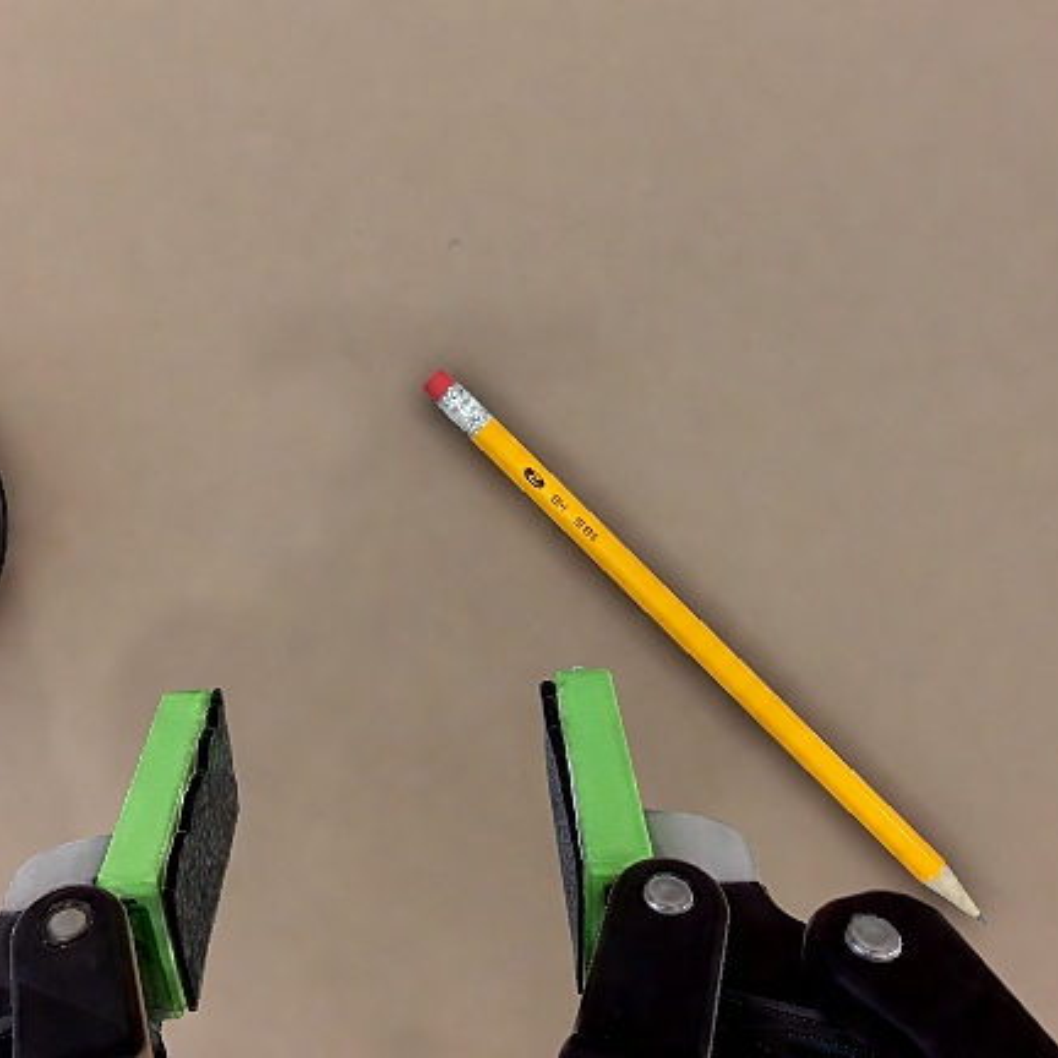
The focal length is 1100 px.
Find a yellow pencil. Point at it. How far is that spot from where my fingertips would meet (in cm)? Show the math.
Where the fingertips would meet: at (387, 727), depth: about 16.1 cm
Yellow pencil: at (907, 846), depth: about 25.7 cm
Forward = object depth - fingertip depth = 25.7 - 16.1 = 9.6 cm
Right of the fingertips: about 12.1 cm
Down from the fingertips: about 4.5 cm
Straight-line distance = sqrt(forward^2 + right^2 + down^2) = sqrt(9.6^2 + 12.1^2 + 4.5^2) = 16.1 cm
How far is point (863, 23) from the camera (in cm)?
25.8
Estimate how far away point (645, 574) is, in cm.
26.0
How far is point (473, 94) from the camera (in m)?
0.265
